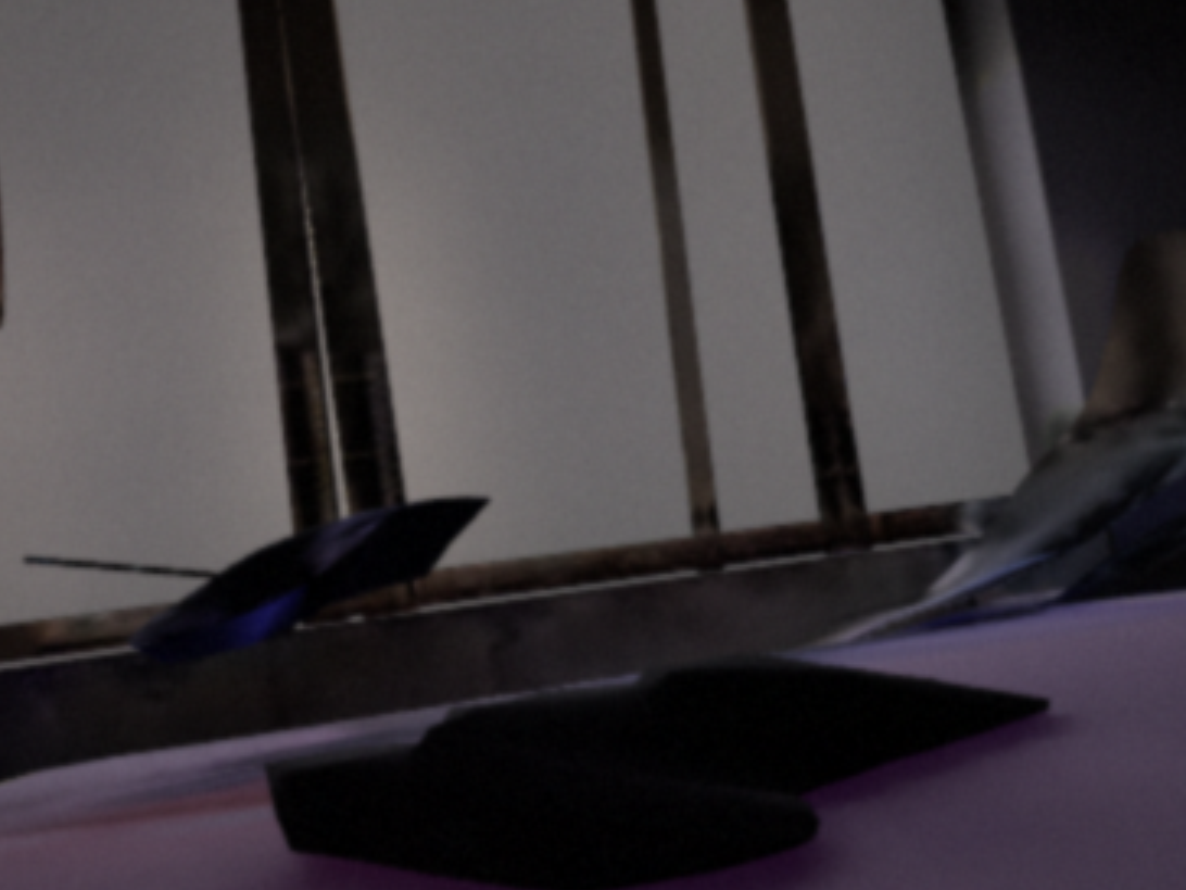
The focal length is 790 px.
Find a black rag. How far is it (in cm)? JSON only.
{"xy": [558, 813], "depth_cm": 11.2}
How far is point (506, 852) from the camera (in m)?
0.111
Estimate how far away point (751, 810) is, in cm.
11.8
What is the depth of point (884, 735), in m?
0.162
